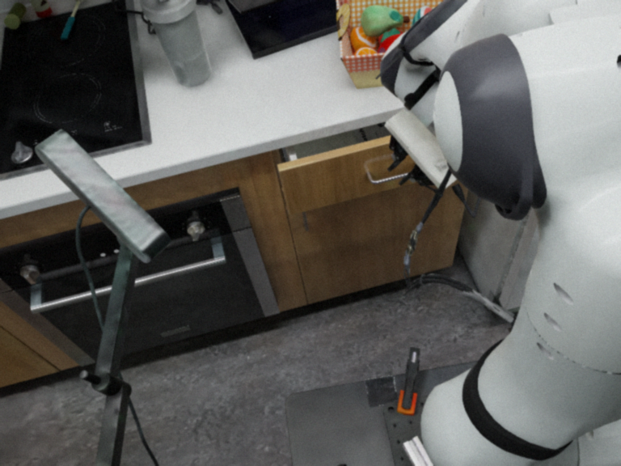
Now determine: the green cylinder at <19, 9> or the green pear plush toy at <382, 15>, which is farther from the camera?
the green cylinder

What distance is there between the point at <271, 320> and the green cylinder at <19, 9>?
43.3 in

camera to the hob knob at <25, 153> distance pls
45.6 in

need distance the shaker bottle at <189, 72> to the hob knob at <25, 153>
14.1 in

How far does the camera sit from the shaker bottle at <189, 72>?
46.9 in

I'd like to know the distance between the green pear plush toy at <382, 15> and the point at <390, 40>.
2.6 in

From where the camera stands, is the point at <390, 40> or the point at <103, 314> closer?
the point at <390, 40>

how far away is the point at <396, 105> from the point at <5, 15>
38.7 in

